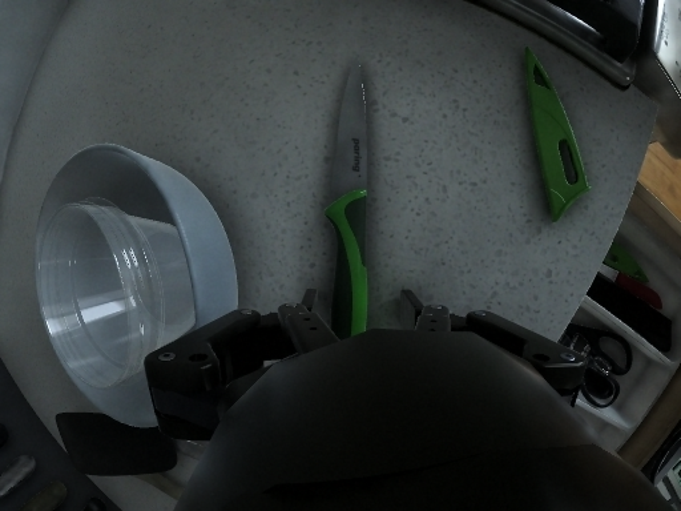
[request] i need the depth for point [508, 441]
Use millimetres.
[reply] 24 mm
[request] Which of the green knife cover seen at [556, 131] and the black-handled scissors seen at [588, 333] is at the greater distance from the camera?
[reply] the black-handled scissors
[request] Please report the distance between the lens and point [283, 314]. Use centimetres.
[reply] 12.7 cm
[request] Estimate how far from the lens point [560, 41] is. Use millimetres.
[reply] 142 mm
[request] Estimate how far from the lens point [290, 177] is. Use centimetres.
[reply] 19.5 cm
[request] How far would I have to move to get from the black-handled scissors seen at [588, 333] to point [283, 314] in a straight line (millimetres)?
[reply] 333 mm
